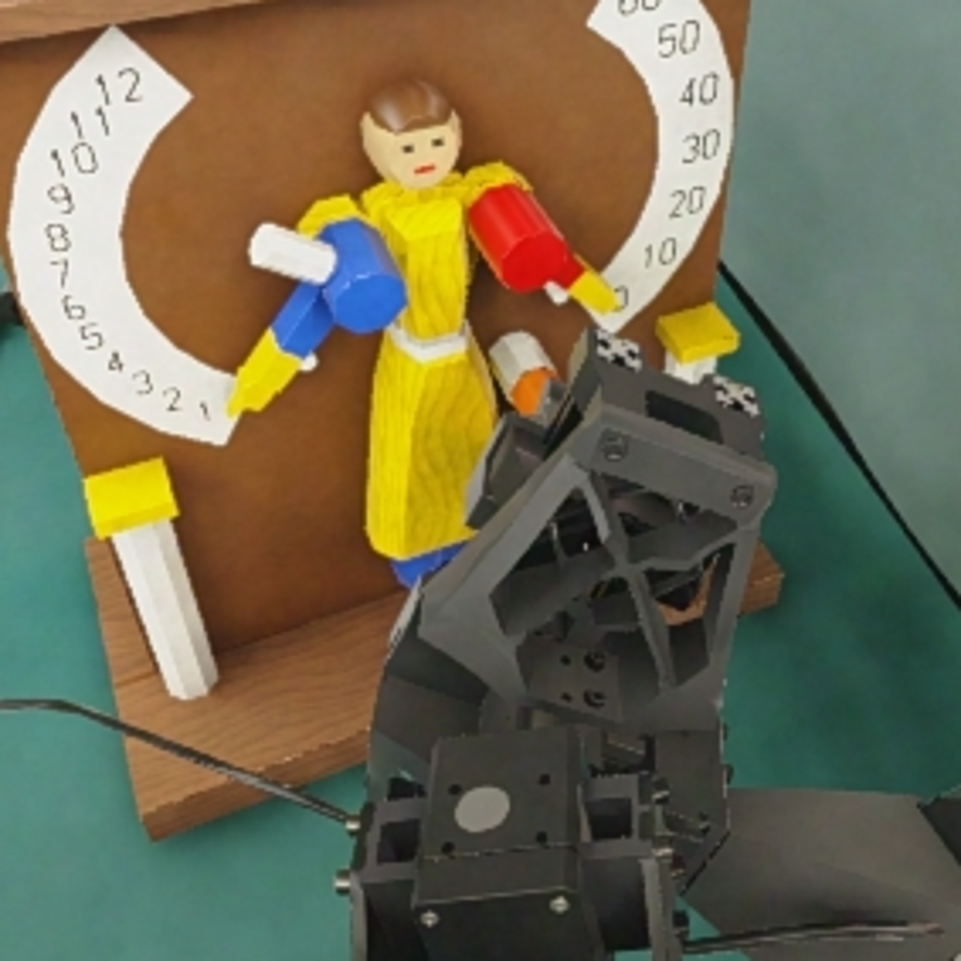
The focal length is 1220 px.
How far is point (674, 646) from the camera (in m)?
0.277
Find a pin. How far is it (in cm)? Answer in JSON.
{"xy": [266, 249], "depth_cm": 29.8}
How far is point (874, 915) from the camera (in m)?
0.258
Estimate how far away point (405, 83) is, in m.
0.312
